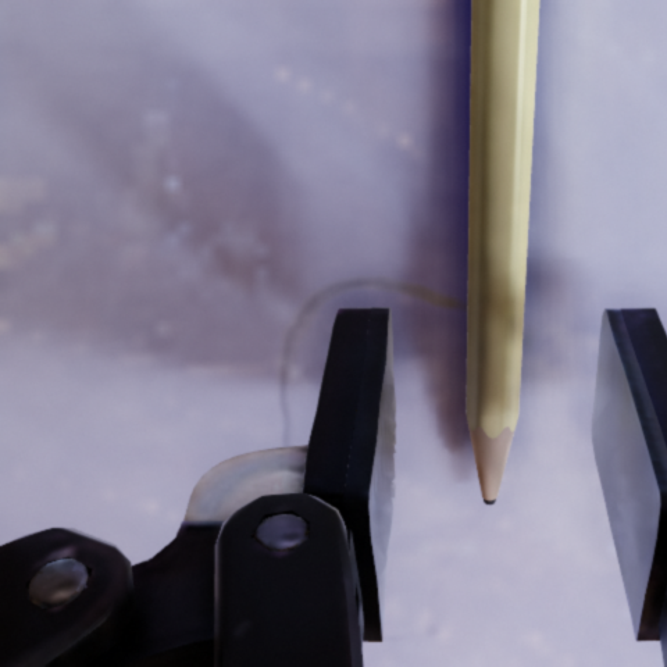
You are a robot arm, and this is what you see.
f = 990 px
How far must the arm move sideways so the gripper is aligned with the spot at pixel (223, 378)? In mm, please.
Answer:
Left by 39 mm.
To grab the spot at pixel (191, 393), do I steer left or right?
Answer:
Left.
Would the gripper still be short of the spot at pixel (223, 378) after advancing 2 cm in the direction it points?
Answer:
Nope.
